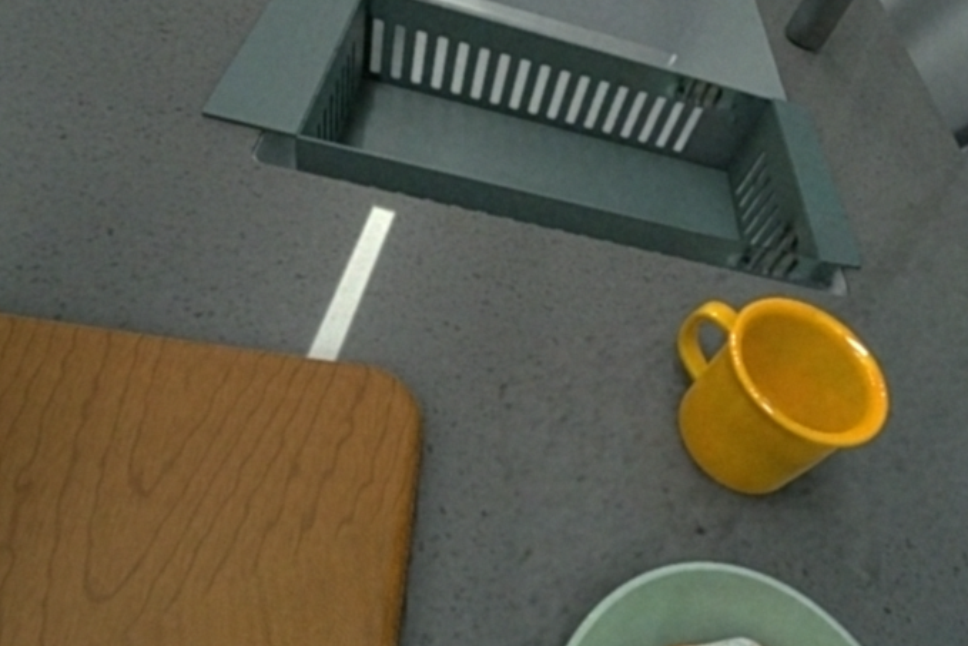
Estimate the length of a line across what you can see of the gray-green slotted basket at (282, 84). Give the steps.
Real size ≈ 44.8 cm
Edges: (240, 49), (846, 222)
Size in the image = sqrt((846 - 240)^2 + (222 - 49)^2) = 630 px
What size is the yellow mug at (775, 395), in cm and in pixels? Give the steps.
Real size ≈ 9.3 cm
Edges: (684, 397), (886, 393)
Size in the image = sqrt((886 - 684)^2 + (397 - 393)^2) = 202 px
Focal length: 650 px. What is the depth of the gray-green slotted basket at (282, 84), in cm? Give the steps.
Distance from the camera = focal length * real size / size in the image = 650 * 44.8 / 630 = 46.2 cm
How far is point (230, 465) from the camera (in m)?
0.260
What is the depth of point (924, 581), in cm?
33.2
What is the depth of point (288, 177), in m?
0.381
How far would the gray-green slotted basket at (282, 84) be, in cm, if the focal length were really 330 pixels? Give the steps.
Distance from the camera = focal length * real size / size in the image = 330 * 44.8 / 630 = 23.5 cm
